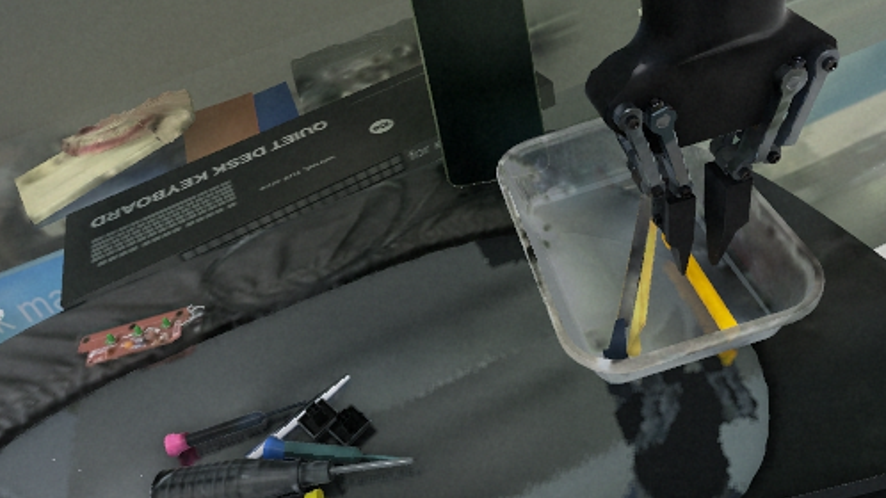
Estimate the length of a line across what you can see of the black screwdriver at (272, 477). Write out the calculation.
Actual span ≈ 12.2 cm
Edges: (149, 496), (412, 457)
Span in the image = sqrt((412 - 149)^2 + (496 - 457)^2) = 266 px
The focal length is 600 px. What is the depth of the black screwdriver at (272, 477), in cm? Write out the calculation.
Distance = focal length * actual span / span in the image = 600 * 12.2 / 266 = 27.5 cm
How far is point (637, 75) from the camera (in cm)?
22.0
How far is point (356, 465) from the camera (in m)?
0.28
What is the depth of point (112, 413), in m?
0.34
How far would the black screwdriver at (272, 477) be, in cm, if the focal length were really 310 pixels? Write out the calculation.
Distance = focal length * actual span / span in the image = 310 * 12.2 / 266 = 14.2 cm
